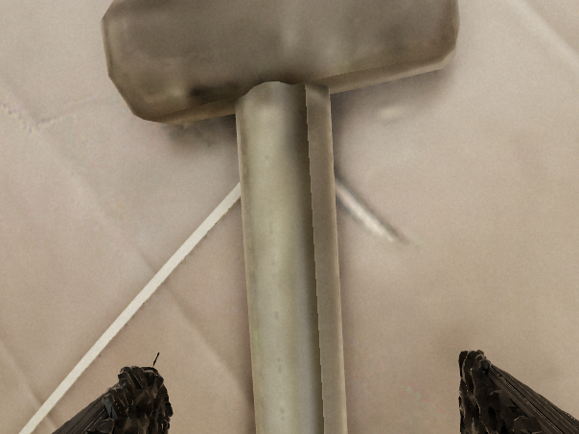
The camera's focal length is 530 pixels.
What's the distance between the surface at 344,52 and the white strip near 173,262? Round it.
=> Just about 0.10 metres.
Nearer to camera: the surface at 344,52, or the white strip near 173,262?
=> The surface at 344,52, by the look of it.
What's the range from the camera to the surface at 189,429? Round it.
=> The camera is 0.20 metres from the surface at 189,429.
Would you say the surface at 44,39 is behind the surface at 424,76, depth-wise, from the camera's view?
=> Yes.
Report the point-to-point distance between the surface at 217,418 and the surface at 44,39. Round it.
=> I get 0.16 metres.
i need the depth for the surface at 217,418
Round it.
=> It's roughly 0.19 metres from the lens.
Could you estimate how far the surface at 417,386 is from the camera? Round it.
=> Its depth is about 0.17 metres.
